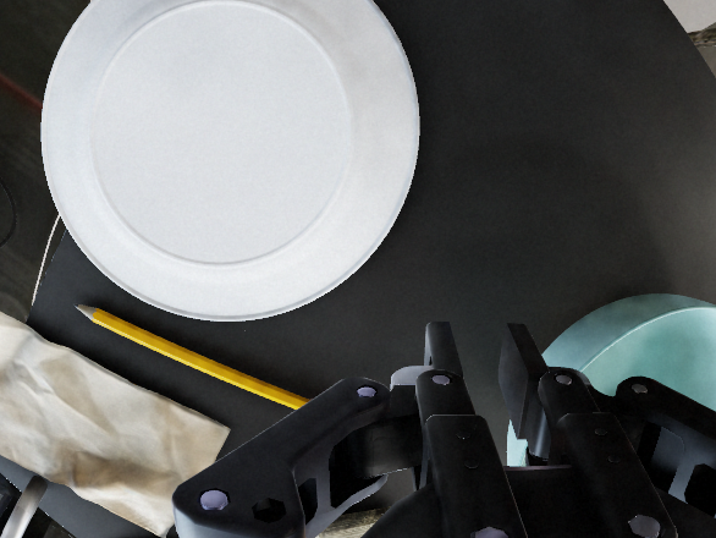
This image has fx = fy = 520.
### Less than 40 cm between the lens and the beige cloth near <88, 434>?
(A) No
(B) Yes
B

### From the point at <698, 138>, how far is the beige cloth near <88, 434>?
(A) 41 cm
(B) 11 cm
(C) 79 cm
(D) 21 cm
A

### How far does the camera sit from the white plate near <187, 182>?
(A) 39 cm
(B) 105 cm
(C) 23 cm
(D) 64 cm
C

### What's the depth to the yellow pencil near <216, 368>?
(A) 60 cm
(B) 27 cm
(C) 40 cm
B

### Camera distance of the point at <370, 406>?
(A) 25 cm
(B) 11 cm
(C) 17 cm
B

